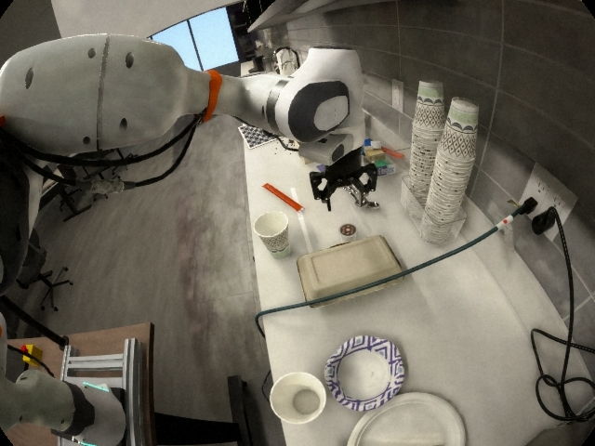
1. whether the spot at pixel x=324, y=30 is farther from the viewer than the spot at pixel x=335, y=367
Return JSON.
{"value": true}
2. how far away is the white paper bowl at x=357, y=378 from the camera in this shot
Use cm. Return JSON.
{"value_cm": 41.8}
3. Measure the spot at pixel x=320, y=261 to the white paper bowl at x=357, y=378, straight line. Use cm. Return JSON.
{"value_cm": 27.0}
4. Can you tell if the spot at pixel x=130, y=140 is more than 10 cm away from the camera? Return JSON.
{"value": true}
5. How far off is the spot at pixel x=278, y=224 from whoever took this picture in cm? Return JSON.
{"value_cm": 66.1}
6. What's the range from the camera to the spot at pixel x=320, y=261 in cm? Return JSON.
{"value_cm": 55.4}
7. Guess how far the spot at pixel x=375, y=198 is from the lens. Use cm. Return JSON.
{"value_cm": 78.2}
8. Estimate how far from the lens the spot at pixel x=119, y=379 is. Use cm. Return JSON.
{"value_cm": 41.5}
